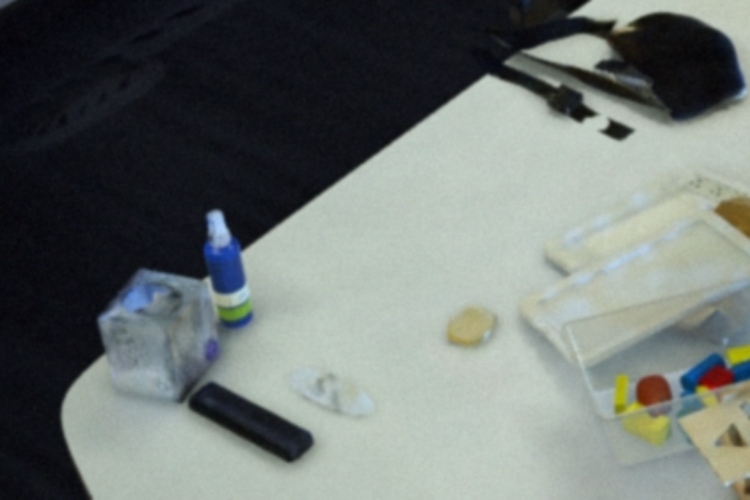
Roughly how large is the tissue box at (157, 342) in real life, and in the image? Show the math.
Actual size ≈ 17.2 cm
Edges: (147, 396), (171, 274)
Apparent size = √((171 - 147)² + (396 - 274)²) = 124 px
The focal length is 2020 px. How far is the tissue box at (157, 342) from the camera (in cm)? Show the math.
Depth = focal length · actual size / apparent size = 2020 · 17.2 / 124 = 280.2 cm
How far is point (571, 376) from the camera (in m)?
2.804
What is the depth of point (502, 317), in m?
2.925
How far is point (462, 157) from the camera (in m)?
3.279
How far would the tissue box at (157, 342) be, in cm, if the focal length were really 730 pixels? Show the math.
Depth = focal length · actual size / apparent size = 730 · 17.2 / 124 = 101.3 cm
